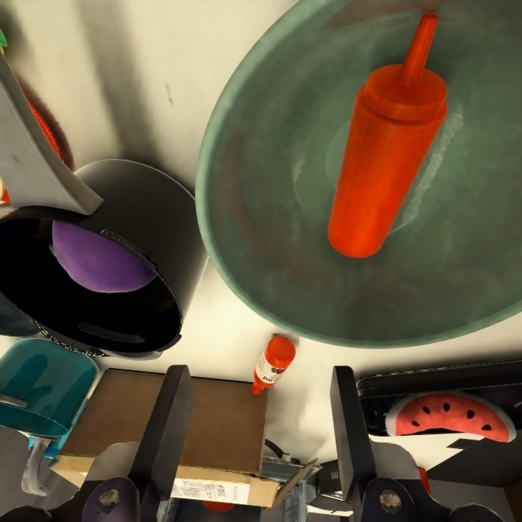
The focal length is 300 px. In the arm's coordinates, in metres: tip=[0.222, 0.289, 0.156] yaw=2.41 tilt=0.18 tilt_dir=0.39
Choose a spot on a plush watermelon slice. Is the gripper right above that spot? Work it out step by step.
Plush watermelon slice: at (477, 414)
Where the gripper would land: (281, 233)
Offset right in the picture ≈ 0.217 m
Offset up in the picture ≈ -0.230 m
Picture right, in the arm's axes = (cos(yaw), sin(yaw)) = (cos(2.41), sin(2.41)) = (-0.744, 0.668)
Picture up, in the arm's axes = (-sin(yaw), cos(yaw)) = (-0.668, -0.744)
Move = offset right × picture right + offset up × picture up = 0.217 × (-0.744, 0.668) + (-0.230) × (-0.668, -0.744) = (-0.008, 0.316) m
Target = tip + move = (0.222, 0.289) + (-0.008, 0.316) = (0.214, 0.605) m
Distance to move = √((-0.008)² + 0.316²) = 0.316 m
Lined up (within 0.02 m)? 0.316 ≥ 0.02, so no
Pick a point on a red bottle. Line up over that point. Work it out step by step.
Red bottle: at (406, 127)
Where the gripper would land: (281, 233)
Offset right in the picture ≈ 0.048 m
Offset up in the picture ≈ 0.072 m
Picture right, in the arm's axes = (cos(yaw), sin(yaw)) = (cos(2.41), sin(2.41)) = (-0.744, 0.668)
Picture up, in the arm's axes = (-sin(yaw), cos(yaw)) = (-0.668, -0.744)
Move = offset right × picture right + offset up × picture up = 0.048 × (-0.744, 0.668) + 0.072 × (-0.668, -0.744) = (-0.084, -0.022) m
Target = tip + move = (0.222, 0.289) + (-0.084, -0.022) = (0.138, 0.267) m
Distance to move = √((-0.084)² + (-0.022)²) = 0.087 m
Already lined up (within 0.02 m)? 0.087 ≥ 0.02, so no
